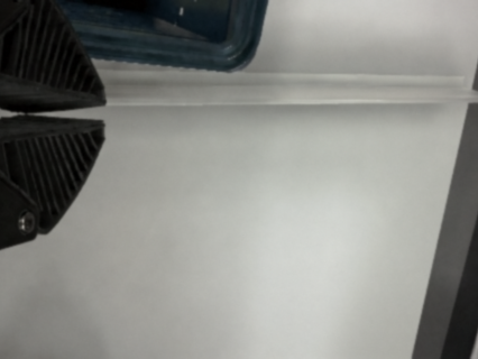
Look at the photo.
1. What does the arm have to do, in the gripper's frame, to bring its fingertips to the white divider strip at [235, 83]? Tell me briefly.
You'd move 0.3 centimeters right, 2.7 centimeters up and 25.5 centimeters forward.
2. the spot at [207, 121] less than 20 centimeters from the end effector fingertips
No.
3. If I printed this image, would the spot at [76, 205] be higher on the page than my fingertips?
No.
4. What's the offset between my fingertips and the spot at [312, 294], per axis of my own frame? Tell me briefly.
5.0 centimeters right, 14.4 centimeters down and 34.8 centimeters forward, gripper frame.
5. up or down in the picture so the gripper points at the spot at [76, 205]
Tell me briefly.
Camera frame says down.
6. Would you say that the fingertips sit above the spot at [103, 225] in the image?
Yes.
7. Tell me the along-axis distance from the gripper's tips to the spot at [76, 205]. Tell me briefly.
I'd say 21.6 centimeters.
